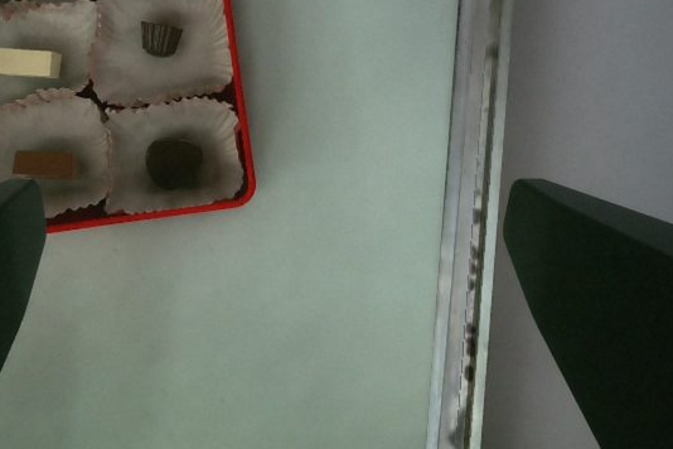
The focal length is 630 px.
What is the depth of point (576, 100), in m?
0.346
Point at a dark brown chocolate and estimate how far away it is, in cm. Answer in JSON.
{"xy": [155, 43], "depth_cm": 36.7}
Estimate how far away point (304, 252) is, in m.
0.391
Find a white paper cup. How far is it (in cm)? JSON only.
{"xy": [51, 33], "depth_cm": 38.9}
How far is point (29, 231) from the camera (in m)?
0.093
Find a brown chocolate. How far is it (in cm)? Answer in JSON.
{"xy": [25, 160], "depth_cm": 36.7}
